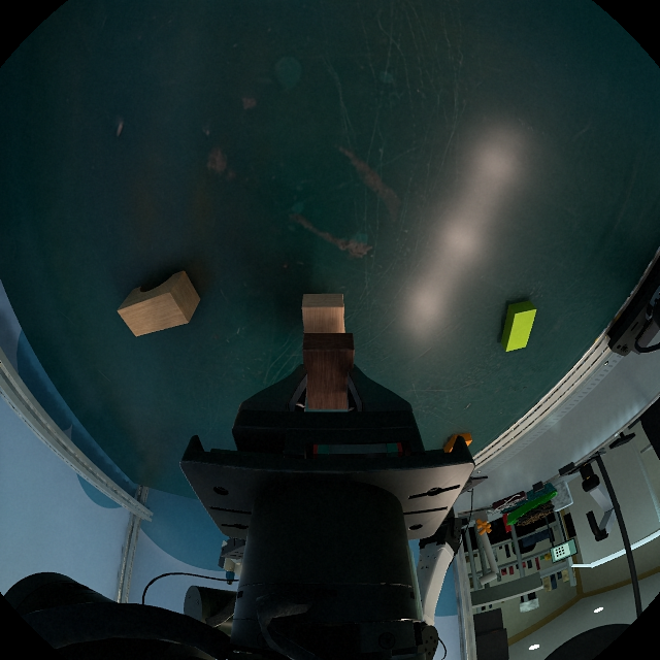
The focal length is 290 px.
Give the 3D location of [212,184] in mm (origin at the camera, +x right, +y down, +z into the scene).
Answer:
(-73, -91, 156)

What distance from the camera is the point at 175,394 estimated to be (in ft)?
0.993

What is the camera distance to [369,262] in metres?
0.198

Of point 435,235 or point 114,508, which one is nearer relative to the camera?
point 435,235

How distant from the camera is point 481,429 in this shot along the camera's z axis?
37.9cm

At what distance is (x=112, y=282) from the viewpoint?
19.8cm

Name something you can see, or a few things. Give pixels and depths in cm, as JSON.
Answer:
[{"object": "natural wood arch block", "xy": [165, 306], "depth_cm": 18.2}, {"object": "dark brown wood block", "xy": [331, 376], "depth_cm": 16.9}, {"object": "green block", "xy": [518, 320], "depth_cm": 21.8}]

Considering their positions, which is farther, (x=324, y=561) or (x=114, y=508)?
(x=114, y=508)

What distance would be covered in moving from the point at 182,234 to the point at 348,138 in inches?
4.98

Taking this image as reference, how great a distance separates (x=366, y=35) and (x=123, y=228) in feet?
0.670

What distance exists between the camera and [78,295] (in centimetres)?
20.4

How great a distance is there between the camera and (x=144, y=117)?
0.390 ft

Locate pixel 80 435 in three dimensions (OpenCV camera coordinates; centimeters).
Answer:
(-48.1, 20.4, 38.8)

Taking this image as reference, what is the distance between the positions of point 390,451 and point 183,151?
0.630ft

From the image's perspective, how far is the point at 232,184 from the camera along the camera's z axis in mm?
157

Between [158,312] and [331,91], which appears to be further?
[158,312]

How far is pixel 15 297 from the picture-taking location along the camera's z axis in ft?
0.642

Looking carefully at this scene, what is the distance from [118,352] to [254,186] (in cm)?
23.4
